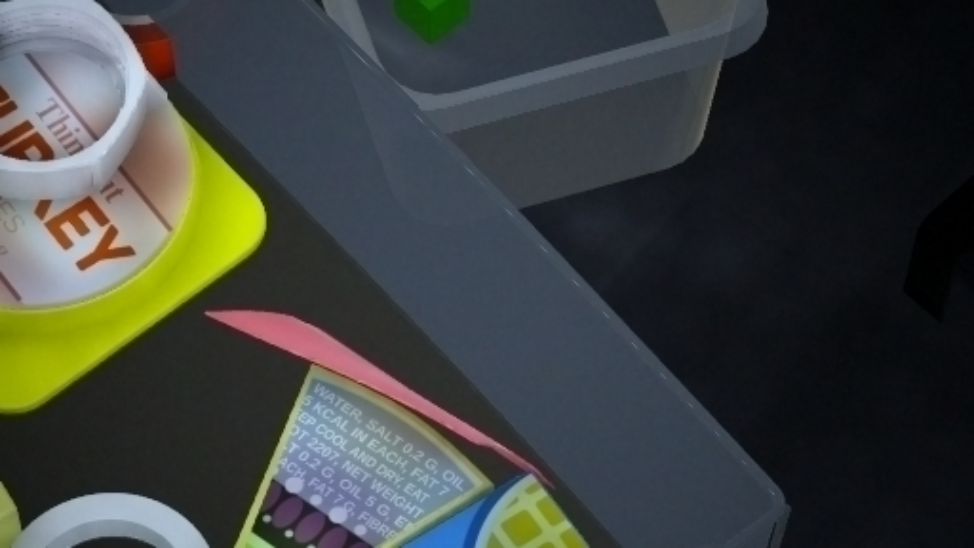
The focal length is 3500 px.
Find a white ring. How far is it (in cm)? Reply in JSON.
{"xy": [69, 526], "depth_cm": 88.0}
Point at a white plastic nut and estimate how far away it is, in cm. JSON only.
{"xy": [48, 29], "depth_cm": 94.3}
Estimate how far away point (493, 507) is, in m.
0.874
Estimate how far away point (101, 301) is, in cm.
91.0
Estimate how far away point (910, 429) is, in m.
1.887
